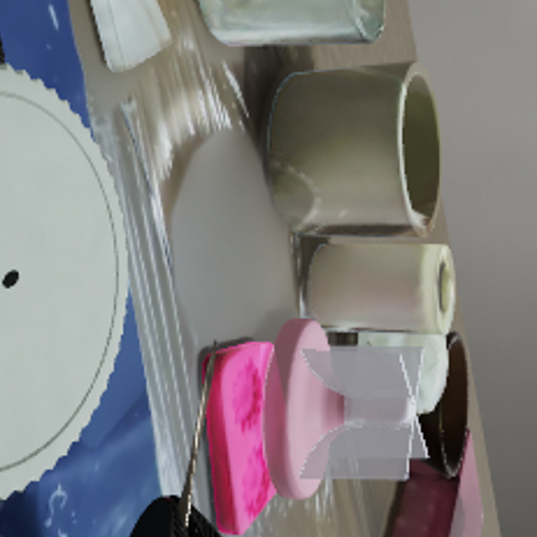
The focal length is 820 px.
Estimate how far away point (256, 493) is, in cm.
38.5
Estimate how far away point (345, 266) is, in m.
0.471
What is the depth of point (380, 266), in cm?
46.5
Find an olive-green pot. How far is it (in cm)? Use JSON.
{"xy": [384, 147], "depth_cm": 40.5}
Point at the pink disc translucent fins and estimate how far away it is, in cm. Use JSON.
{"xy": [342, 396], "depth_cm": 41.9}
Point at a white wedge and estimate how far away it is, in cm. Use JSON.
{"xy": [129, 26], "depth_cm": 29.3}
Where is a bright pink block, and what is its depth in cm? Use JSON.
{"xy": [238, 407], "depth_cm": 36.9}
